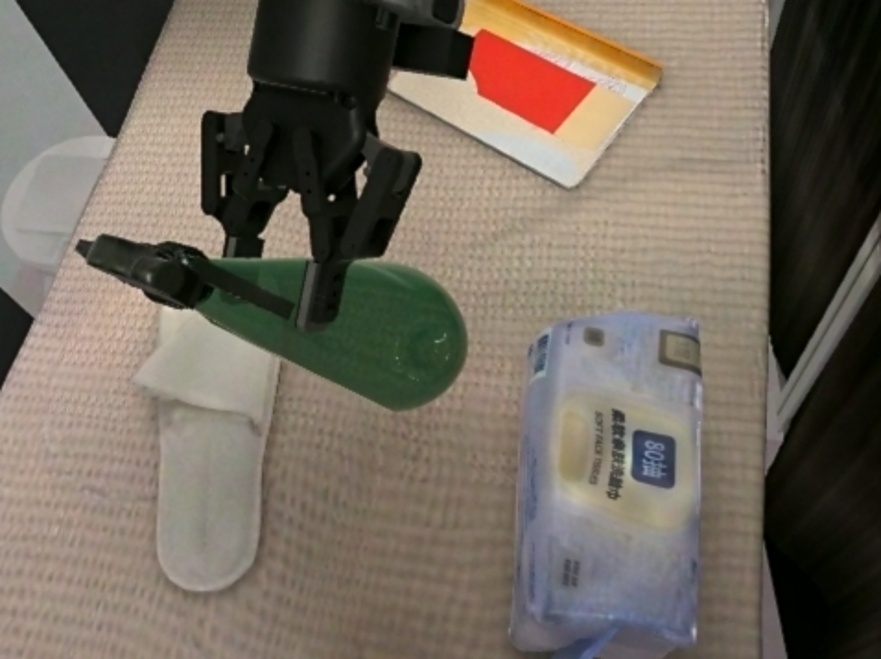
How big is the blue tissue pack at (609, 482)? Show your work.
Physical span: about 20.9 cm
Endpoints: (602, 658), (617, 313)
Apparent span = sqrt((617 - 602)^2 + (658 - 313)^2) = 345 px
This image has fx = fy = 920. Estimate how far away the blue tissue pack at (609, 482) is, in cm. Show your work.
Distance from the camera = focal length * physical span / apparent span = 920 * 20.9 / 345 = 55.7 cm
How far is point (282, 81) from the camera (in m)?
0.455
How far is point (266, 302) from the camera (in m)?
0.402
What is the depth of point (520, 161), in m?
0.792
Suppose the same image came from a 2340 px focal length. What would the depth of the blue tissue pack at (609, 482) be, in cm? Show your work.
Distance from the camera = focal length * physical span / apparent span = 2340 * 20.9 / 345 = 141.8 cm
